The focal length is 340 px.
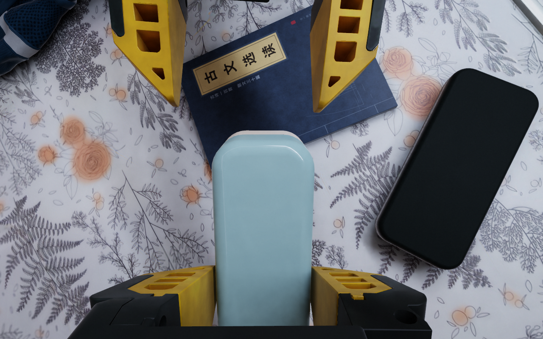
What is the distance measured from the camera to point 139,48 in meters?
0.16

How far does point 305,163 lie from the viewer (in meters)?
0.13

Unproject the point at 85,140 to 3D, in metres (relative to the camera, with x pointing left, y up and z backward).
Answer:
(0.202, 0.031, -0.366)

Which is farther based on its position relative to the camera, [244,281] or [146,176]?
[146,176]

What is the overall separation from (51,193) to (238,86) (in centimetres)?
23.5

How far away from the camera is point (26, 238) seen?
36.3 cm

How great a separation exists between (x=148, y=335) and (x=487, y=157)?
0.914 ft

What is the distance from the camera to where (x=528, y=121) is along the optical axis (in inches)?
10.41

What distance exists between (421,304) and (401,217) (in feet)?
0.61

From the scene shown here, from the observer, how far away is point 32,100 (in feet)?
1.26

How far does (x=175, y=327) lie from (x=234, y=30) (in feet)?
1.08

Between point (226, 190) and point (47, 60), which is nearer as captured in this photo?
point (226, 190)

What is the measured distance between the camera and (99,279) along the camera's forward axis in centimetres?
34.3

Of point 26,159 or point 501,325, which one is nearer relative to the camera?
point 501,325

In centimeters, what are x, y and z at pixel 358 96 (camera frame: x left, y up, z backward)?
(-8.1, 6.8, -31.5)

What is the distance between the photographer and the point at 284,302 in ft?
0.48

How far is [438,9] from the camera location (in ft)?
1.05
